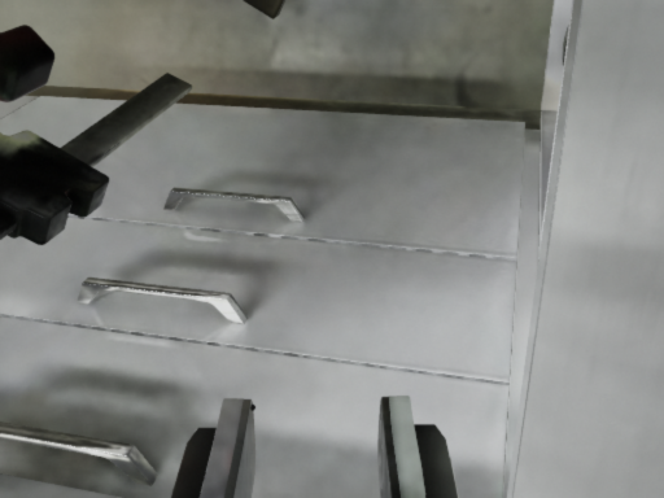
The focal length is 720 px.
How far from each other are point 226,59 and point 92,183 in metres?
0.964

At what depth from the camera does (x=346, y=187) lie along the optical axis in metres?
0.910

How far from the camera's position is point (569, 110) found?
0.753 ft

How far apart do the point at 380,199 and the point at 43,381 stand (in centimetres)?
44.1

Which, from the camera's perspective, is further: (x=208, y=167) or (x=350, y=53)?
(x=350, y=53)

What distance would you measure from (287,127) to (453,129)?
0.818ft

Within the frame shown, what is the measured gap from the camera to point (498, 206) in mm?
851

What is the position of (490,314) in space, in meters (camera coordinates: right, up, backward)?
(0.149, -0.062, -0.673)

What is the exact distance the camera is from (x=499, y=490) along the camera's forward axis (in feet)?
1.640

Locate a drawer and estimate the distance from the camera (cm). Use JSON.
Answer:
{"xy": [258, 284], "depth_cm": 73.1}

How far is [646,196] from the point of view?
0.238 metres

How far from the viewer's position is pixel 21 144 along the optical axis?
341 mm

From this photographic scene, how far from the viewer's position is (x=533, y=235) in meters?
0.793

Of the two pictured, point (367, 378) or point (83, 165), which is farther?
point (367, 378)

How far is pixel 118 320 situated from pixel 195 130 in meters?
0.479

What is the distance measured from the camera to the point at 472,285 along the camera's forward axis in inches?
28.10

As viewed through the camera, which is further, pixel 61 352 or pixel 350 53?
pixel 350 53

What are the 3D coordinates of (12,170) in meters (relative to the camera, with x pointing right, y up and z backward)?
(-0.145, 0.036, -0.324)
